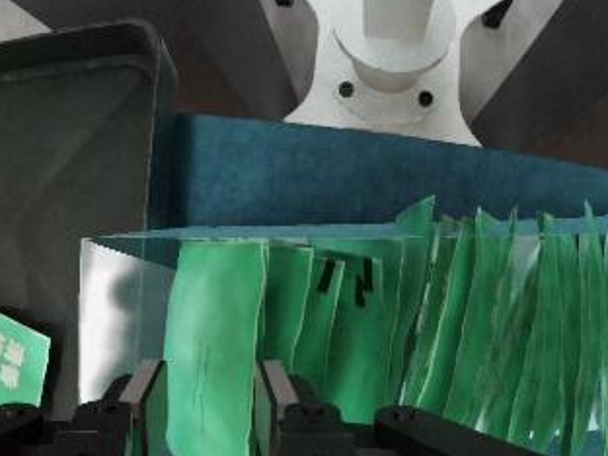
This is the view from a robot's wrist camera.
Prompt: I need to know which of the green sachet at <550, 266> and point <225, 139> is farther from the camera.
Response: point <225, 139>

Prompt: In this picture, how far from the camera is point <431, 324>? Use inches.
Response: 5.2

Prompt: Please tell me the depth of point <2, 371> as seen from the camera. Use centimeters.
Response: 21.3

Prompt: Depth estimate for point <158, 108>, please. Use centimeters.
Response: 19.7

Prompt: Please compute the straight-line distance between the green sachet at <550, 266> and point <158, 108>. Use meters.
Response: 0.166

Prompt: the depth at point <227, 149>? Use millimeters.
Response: 223

